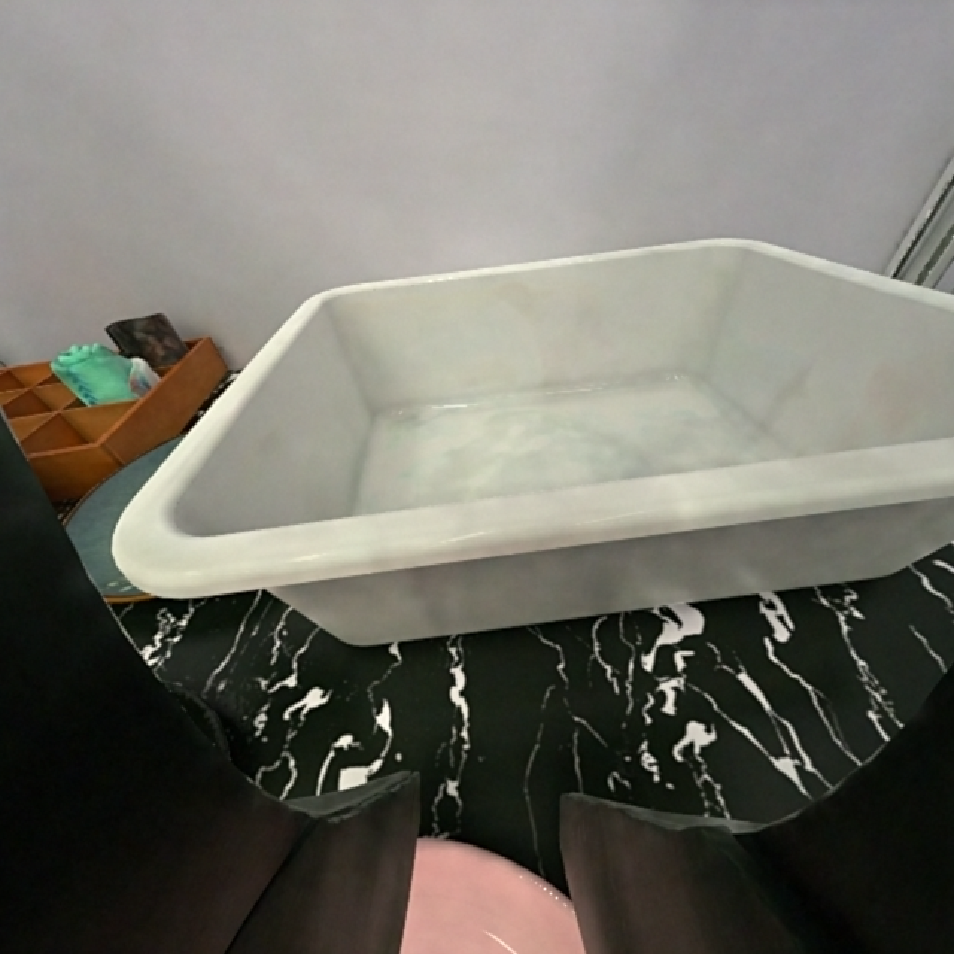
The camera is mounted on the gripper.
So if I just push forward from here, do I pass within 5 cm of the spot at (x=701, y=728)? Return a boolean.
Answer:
False
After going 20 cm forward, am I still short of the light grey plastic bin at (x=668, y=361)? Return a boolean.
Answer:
True
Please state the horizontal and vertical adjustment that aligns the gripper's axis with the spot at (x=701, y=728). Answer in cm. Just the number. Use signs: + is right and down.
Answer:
10.1, 4.9
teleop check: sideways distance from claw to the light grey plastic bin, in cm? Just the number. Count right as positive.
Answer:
19.8
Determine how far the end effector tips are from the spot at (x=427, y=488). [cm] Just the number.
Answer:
23.2
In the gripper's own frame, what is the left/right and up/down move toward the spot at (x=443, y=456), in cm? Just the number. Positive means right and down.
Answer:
-3.5, -7.3
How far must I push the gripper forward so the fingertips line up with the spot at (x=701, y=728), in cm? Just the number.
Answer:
7.9
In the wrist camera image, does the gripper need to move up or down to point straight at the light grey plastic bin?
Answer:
up
